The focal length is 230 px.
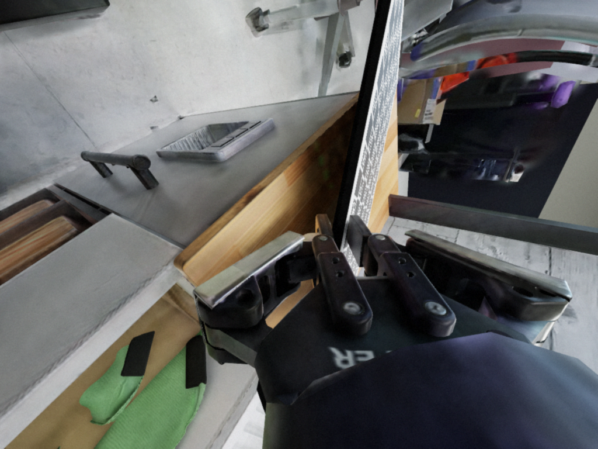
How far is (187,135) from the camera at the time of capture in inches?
15.20

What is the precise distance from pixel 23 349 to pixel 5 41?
0.60 meters

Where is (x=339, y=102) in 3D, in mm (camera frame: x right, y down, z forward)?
(58, -175, 331)

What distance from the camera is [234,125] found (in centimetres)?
36.4

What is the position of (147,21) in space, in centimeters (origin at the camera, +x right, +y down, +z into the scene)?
(-36.4, -48.8, 55.7)

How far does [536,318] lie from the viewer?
7.9cm

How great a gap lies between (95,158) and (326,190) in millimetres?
314

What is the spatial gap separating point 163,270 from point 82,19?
2.163ft

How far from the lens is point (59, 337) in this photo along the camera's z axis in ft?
0.41

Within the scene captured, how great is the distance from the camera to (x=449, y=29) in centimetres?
59.7

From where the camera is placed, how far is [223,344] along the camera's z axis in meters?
0.08

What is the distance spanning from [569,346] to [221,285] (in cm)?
38.5

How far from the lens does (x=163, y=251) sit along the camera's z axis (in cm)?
15.9

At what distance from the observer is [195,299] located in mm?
84

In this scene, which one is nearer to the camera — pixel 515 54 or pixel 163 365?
pixel 163 365

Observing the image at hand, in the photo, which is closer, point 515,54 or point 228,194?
point 228,194

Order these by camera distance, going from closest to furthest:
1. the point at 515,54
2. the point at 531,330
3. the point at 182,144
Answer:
the point at 531,330 → the point at 182,144 → the point at 515,54
